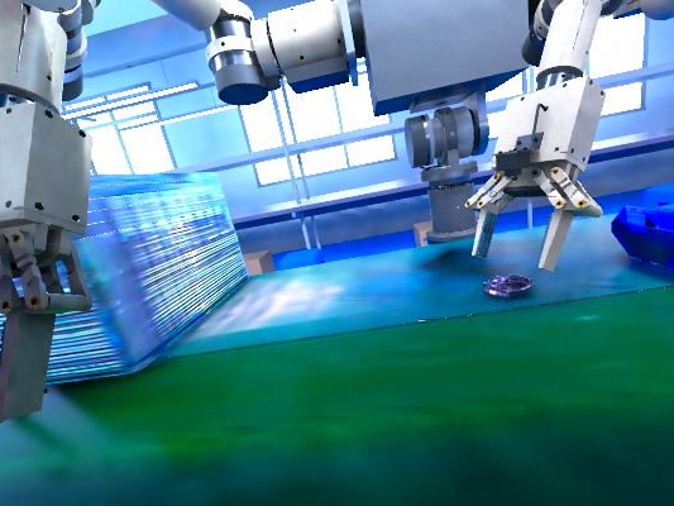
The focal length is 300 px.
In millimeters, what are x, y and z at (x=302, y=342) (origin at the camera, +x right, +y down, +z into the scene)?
(-35, 95, 319)

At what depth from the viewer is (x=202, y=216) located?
490mm

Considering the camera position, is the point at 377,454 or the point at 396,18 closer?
the point at 377,454

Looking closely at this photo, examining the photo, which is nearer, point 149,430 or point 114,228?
point 149,430

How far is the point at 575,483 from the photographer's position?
0.451 ft

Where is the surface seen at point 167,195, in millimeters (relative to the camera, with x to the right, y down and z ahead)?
(-231, -78, 420)

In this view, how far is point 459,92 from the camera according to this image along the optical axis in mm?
584

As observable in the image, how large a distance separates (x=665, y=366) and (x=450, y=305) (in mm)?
166

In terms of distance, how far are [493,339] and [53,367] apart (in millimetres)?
457

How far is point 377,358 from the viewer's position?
10.38 inches

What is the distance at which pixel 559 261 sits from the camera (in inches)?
14.89

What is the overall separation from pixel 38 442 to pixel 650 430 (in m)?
0.427

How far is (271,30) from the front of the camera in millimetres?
585

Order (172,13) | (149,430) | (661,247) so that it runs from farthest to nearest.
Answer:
(172,13), (661,247), (149,430)

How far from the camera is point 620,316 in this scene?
246 mm

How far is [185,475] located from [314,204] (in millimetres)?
2091

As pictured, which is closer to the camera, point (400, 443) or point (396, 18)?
point (400, 443)

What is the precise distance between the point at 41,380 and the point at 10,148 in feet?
0.479

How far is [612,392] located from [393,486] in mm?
147

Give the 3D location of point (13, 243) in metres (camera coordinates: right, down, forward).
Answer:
(-0.193, -0.005, 0.187)

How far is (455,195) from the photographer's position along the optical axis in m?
0.640

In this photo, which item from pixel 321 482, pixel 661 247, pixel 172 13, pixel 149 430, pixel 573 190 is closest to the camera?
pixel 321 482

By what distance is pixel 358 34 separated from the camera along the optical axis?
1.923 ft
